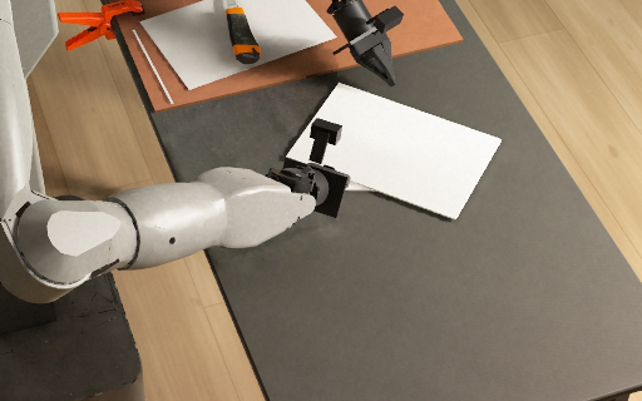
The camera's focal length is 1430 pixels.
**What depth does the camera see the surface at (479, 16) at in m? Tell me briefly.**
Around 3.69 metres.

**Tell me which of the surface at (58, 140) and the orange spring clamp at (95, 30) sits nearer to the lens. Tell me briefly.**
The orange spring clamp at (95, 30).

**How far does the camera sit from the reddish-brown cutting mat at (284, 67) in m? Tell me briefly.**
2.49 metres.

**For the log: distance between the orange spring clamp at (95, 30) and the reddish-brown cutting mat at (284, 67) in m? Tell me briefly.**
About 0.36 metres, straight-line.

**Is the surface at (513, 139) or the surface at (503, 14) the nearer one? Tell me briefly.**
The surface at (513, 139), I think.

